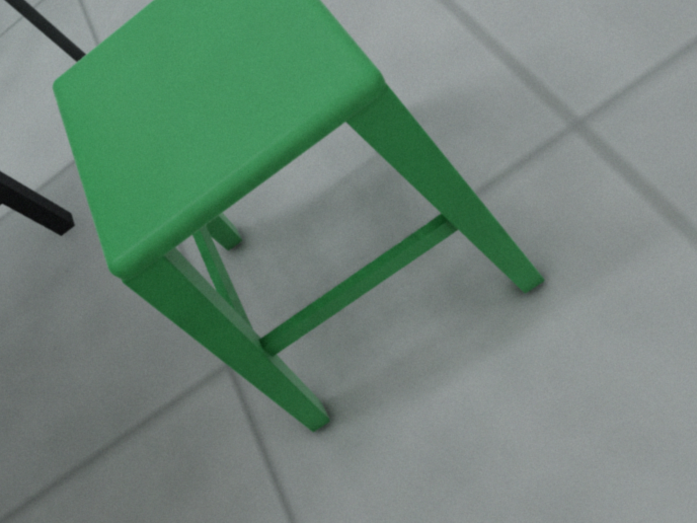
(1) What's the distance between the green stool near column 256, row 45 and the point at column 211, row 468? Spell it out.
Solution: six hundred nineteen millimetres
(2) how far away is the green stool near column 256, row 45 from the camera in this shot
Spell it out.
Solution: five hundred sixty-nine millimetres
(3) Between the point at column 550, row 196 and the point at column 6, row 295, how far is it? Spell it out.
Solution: one thousand four millimetres
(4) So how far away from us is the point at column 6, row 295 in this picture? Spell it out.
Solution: one thousand two hundred forty-three millimetres
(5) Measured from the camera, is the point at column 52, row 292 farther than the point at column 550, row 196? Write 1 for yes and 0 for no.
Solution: 1
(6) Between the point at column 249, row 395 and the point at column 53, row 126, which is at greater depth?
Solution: the point at column 53, row 126
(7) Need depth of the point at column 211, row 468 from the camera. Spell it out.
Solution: nine hundred forty-two millimetres
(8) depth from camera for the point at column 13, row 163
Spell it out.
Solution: one thousand three hundred ninety-six millimetres
